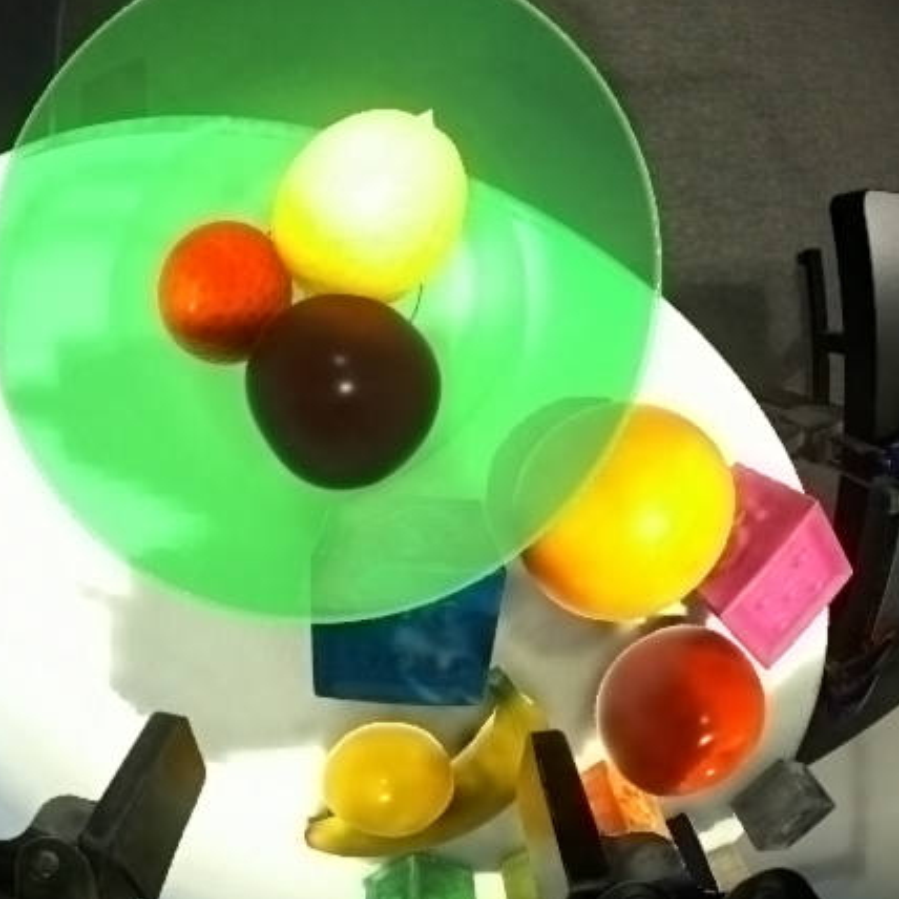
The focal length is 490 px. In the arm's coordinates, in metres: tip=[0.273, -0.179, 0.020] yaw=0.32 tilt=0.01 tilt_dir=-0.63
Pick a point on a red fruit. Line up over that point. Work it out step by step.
Red fruit: pixel (677, 696)
Where the gripper would land: (370, 618)
Offset right in the image ≈ 0.111 m
Offset up in the image ≈ -0.049 m
Image right, in the arm's axes = (cos(yaw), sin(yaw)) = (cos(0.32), sin(0.32)) = (0.949, 0.315)
Image up, in the arm's axes = (-sin(yaw), cos(yaw)) = (-0.315, 0.949)
Move = offset right * image right + offset up * image up = 0.111 * (0.949, 0.315) + (-0.049) * (-0.315, 0.949) = (0.121, -0.012) m
New position = tip + move = (0.273, -0.179) + (0.121, -0.012) = (0.394, -0.191) m
Distance to move = sqrt(0.121^2 + (-0.012)^2) = 0.122 m
Lined up before the move (within 0.02 m)? 0.122 >= 0.02, so no
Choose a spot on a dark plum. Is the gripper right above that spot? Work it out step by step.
Dark plum: pixel (372, 381)
Where the gripper would land: (370, 618)
Offset right in the image ≈ 0.003 m
Offset up in the image ≈ 0.070 m
Image right, in the arm's axes = (cos(yaw), sin(yaw)) = (cos(0.32), sin(0.32)) = (0.949, 0.315)
Image up, in the arm's axes = (-sin(yaw), cos(yaw)) = (-0.315, 0.949)
Move = offset right * image right + offset up * image up = 0.003 * (0.949, 0.315) + 0.070 * (-0.315, 0.949) = (-0.019, 0.067) m
New position = tip + move = (0.273, -0.179) + (-0.019, 0.067) = (0.254, -0.112) m
Distance to move = sqrt((-0.019)^2 + 0.067^2) = 0.070 m
Lined up (within 0.02 m)? 0.070 >= 0.02, so no
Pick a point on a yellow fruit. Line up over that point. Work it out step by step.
Yellow fruit: pixel (379, 769)
Where the gripper would land: (370, 618)
Offset right in the image ≈ 0.000 m
Offset up in the image ≈ -0.087 m
Image right, in the arm's axes = (cos(yaw), sin(yaw)) = (cos(0.32), sin(0.32)) = (0.949, 0.315)
Image up, in the arm's axes = (-sin(yaw), cos(yaw)) = (-0.315, 0.949)
Move = offset right * image right + offset up * image up = 0.000 * (0.949, 0.315) + (-0.087) * (-0.315, 0.949) = (0.027, -0.083) m
New position = tip + move = (0.273, -0.179) + (0.027, -0.083) = (0.300, -0.262) m
Distance to move = sqrt(0.027^2 + (-0.083)^2) = 0.087 m
Lined up before the move (within 0.02 m)? 0.087 >= 0.02, so no
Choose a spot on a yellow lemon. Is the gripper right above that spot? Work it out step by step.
Yellow lemon: pixel (404, 200)
Where the gripper would land: (370, 618)
Offset right in the image ≈ 0.010 m
Offset up in the image ≈ 0.113 m
Image right, in the arm's axes = (cos(yaw), sin(yaw)) = (cos(0.32), sin(0.32)) = (0.949, 0.315)
Image up, in the arm's axes = (-sin(yaw), cos(yaw)) = (-0.315, 0.949)
Move = offset right * image right + offset up * image up = 0.010 * (0.949, 0.315) + 0.113 * (-0.315, 0.949) = (-0.026, 0.110) m
New position = tip + move = (0.273, -0.179) + (-0.026, 0.110) = (0.247, -0.069) m
Distance to move = sqrt((-0.026)^2 + 0.110^2) = 0.113 m
Lined up (within 0.02 m)? 0.113 >= 0.02, so no
